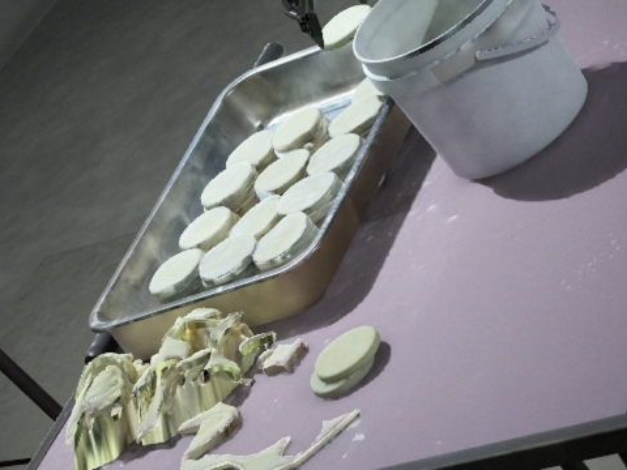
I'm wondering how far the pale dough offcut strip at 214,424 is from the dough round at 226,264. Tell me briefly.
Roughly 0.7 ft.
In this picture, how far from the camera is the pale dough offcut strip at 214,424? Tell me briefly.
The pale dough offcut strip at 214,424 sits about 10.6 ft away.
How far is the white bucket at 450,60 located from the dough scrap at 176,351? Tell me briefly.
Approximately 1.4 ft.
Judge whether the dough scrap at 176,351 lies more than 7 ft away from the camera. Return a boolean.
True
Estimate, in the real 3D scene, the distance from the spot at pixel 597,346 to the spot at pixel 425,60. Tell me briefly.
Just about 1.5 ft.
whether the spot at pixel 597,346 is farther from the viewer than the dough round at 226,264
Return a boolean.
False
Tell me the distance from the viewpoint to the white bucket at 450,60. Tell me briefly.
Maybe 10.6 ft.
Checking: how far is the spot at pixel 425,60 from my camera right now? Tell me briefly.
I'd estimate 10.6 ft.
